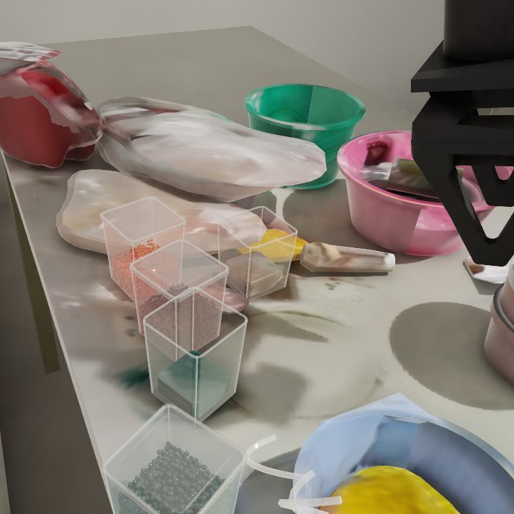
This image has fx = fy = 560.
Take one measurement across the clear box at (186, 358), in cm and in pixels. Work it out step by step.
Real size ≈ 7.8 cm
Opposite edges: (161, 401), (221, 301)
Size in pixels = √((221 − 161)² + (401 − 301)²) = 117 px
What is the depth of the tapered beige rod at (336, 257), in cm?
47.1
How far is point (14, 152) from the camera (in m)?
0.657
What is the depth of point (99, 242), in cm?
50.3
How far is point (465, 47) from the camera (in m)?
0.253
